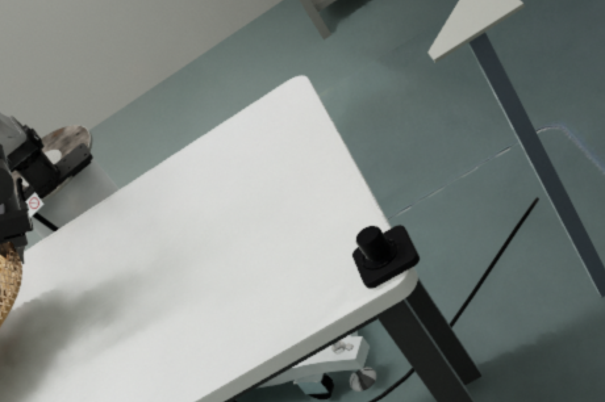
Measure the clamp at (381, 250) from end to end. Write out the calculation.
Physical size ≈ 7.5 cm
Endpoints: (355, 264), (410, 237)
Apparent size = √((410 - 355)² + (264 - 237)²) = 61 px
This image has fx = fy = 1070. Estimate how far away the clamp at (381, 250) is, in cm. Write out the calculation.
Distance = focal length × physical size / apparent size = 1070 × 7.5 / 61 = 131.6 cm
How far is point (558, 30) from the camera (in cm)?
270.6
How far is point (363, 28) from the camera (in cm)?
327.7
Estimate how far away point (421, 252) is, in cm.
245.5
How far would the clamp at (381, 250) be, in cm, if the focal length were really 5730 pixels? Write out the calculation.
Distance = focal length × physical size / apparent size = 5730 × 7.5 / 61 = 704.5 cm
